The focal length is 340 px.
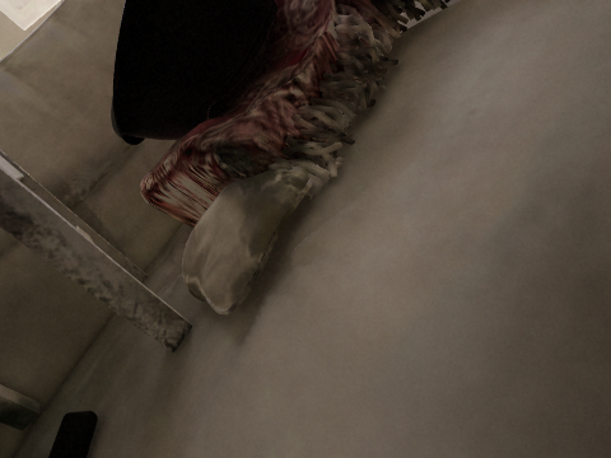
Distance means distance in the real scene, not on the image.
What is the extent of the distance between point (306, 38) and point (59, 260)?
342 millimetres

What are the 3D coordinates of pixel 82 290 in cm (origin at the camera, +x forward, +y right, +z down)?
(52.0, -36.0, 9.8)

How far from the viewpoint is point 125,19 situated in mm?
306

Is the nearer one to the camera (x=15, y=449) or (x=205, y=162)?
(x=205, y=162)

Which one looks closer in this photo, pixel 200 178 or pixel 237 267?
pixel 237 267

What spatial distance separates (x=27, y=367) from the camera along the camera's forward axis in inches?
19.09

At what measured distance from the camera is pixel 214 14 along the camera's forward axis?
350mm

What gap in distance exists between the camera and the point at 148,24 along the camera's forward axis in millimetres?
326

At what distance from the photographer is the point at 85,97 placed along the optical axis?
1.771 feet

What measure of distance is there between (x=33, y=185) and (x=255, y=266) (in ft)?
1.228

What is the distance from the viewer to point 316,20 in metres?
0.377

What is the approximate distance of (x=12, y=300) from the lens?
1.561 feet

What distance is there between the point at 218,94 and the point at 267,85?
0.061 m

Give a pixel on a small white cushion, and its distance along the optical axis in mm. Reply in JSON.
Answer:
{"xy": [219, 271], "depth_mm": 250}

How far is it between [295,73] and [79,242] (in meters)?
0.249

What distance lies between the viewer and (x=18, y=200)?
223 mm

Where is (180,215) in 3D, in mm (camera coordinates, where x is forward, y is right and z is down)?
(490, -190, -20)

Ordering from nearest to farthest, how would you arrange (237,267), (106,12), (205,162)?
1. (237,267)
2. (205,162)
3. (106,12)
